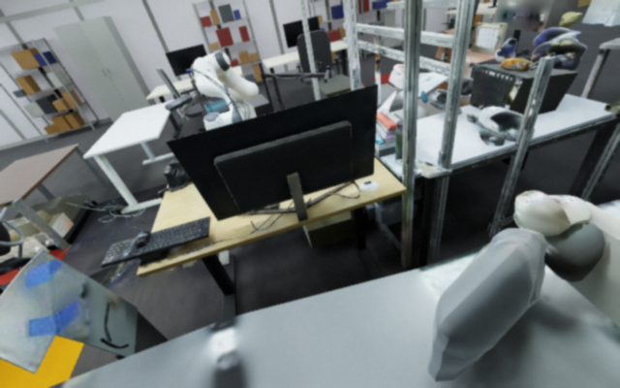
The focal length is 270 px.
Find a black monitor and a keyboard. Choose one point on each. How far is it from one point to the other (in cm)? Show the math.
Black monitor: at (232, 165), depth ~ 94.3 cm
Keyboard: at (115, 249), depth ~ 115.3 cm
Difference across the image ~ 65.1 cm
Depth difference = 115.3 - 94.3 = 21.0 cm
Distance = sqrt(difference across the image**2 + depth difference**2) = sqrt(65.1**2 + 21.0**2) = 68.4 cm
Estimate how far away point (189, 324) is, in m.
1.741
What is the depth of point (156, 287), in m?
2.040
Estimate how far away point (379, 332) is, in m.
0.798
